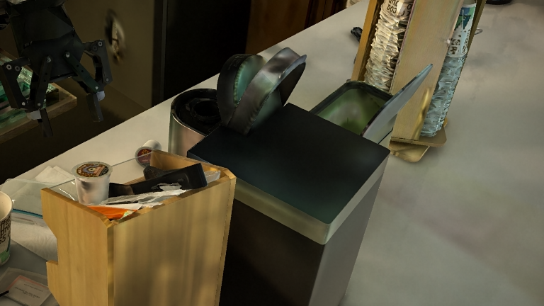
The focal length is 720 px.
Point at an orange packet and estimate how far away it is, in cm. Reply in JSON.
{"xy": [128, 211], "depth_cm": 76.6}
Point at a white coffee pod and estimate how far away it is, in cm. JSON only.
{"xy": [98, 173], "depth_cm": 90.3}
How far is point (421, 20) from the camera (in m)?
1.41
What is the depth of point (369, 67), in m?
1.54
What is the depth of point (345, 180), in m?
0.99
